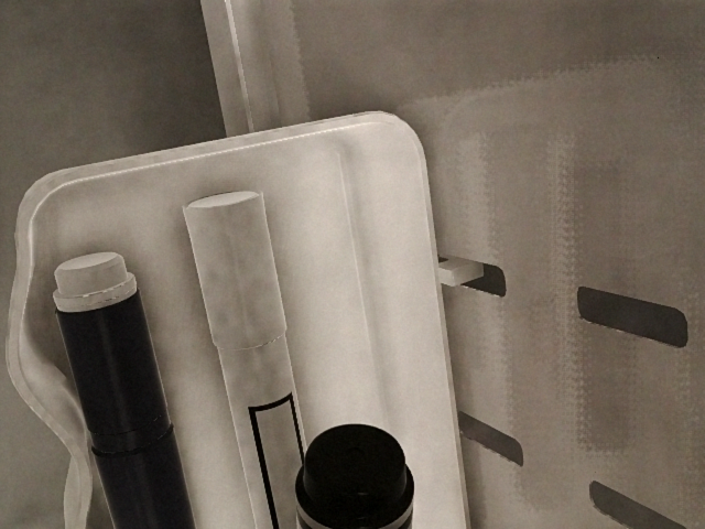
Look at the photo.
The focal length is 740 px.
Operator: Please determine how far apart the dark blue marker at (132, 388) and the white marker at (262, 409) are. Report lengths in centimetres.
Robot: 3.0
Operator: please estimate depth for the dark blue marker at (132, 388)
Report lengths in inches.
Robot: 5.9
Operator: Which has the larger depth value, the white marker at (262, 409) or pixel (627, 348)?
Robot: white marker at (262, 409)
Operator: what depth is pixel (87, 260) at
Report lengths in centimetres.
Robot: 15.0
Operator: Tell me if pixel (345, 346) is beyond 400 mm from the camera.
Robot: No.
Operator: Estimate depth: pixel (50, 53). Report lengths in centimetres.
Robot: 54.2
